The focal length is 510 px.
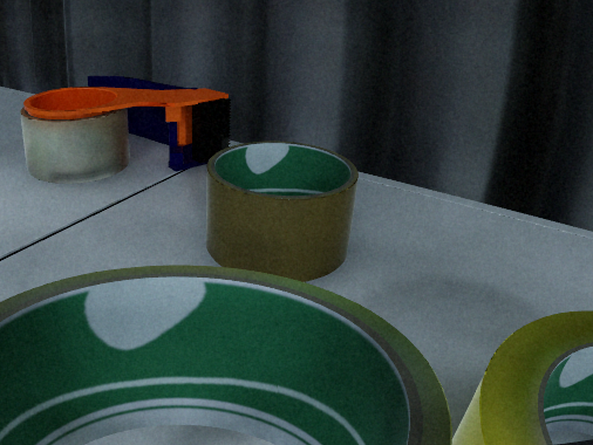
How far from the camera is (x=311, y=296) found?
0.359 ft

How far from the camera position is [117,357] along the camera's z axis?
4.53 inches

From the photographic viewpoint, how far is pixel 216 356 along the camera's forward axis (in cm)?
12.2

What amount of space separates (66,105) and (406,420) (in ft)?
1.325

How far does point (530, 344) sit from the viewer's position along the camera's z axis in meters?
0.163

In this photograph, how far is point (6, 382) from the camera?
0.292 ft

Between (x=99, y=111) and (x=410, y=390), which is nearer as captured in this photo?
(x=410, y=390)

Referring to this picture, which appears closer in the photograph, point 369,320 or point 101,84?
point 369,320

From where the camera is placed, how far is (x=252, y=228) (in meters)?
0.254

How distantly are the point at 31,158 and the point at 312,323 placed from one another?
322mm

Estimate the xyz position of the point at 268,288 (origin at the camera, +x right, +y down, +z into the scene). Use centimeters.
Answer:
(-0.6, 1.5, 11.2)

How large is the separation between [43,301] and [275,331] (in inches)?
2.05

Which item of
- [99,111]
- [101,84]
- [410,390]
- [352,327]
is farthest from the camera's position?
[101,84]

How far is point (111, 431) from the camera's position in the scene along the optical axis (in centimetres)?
12.2

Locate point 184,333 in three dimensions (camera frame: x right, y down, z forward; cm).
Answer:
(-2.6, 2.7, 11.9)

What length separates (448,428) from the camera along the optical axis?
7.2 centimetres

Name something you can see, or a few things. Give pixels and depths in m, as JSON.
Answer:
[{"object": "brown tape roll", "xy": [292, 216], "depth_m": 0.249}]

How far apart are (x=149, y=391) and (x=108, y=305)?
0.096 ft
